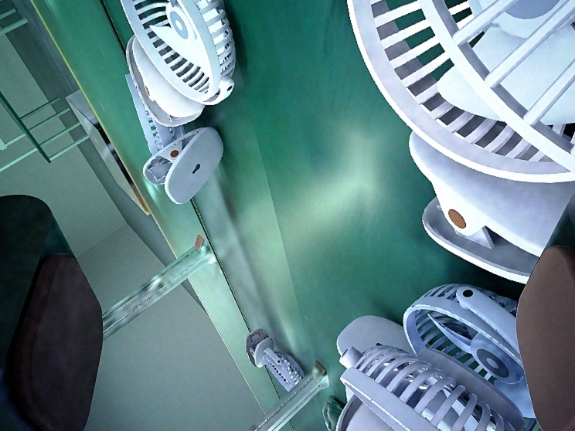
Which of these two is further from the camera: point [321, 375], the white fan at [190, 167]?
point [321, 375]
Give me the depth of point [304, 284]. I need it in millimetres. Leave out the unit.
762
camera to point [195, 140] distance pls
I need it in millimetres. Leave out the unit.
634
Which is more close to camera, point [218, 118] or point [206, 290]?
point [218, 118]
What's the front-to-back distance from point [77, 417] to point [484, 411], relative to the camera? I need it in millimetres. Leave out the unit.
173
Measure the straight-line distance from point [77, 417] to the white fan at [190, 167]. I need it in millimetres. Leave out the unit.
567
